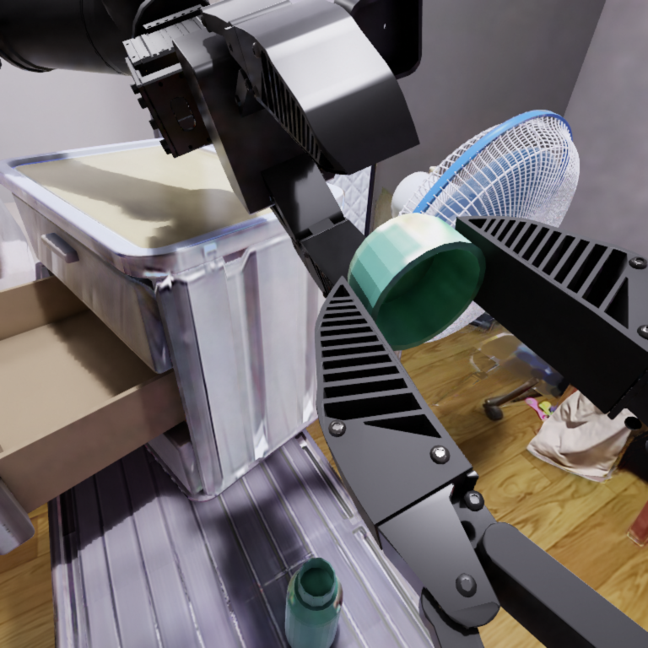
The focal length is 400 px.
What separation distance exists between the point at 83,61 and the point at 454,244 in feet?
1.34

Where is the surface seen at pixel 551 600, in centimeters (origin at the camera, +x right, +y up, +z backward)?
(3.6, -4.3, -6.2)

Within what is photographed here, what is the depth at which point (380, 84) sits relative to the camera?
0.10 m

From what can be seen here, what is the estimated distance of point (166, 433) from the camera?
479 millimetres

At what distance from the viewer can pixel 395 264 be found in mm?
104

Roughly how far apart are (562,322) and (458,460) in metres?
0.05

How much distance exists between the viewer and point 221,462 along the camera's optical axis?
0.50 meters

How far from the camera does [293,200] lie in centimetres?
20.2

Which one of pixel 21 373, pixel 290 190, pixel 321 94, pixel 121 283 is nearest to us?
pixel 321 94

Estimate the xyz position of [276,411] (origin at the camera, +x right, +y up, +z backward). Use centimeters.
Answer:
(-6.5, -11.9, -54.4)

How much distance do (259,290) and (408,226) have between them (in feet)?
1.05

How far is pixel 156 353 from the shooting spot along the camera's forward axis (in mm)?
378

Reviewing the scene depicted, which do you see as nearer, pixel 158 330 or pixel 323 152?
pixel 323 152

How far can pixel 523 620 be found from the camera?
7.8 cm

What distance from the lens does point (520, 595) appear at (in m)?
0.07

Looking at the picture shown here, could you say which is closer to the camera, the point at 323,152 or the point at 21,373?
the point at 323,152

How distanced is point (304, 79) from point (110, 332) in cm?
59.0

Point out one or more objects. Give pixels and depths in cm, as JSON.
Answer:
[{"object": "green bottle", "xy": [321, 596], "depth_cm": 36.3}]
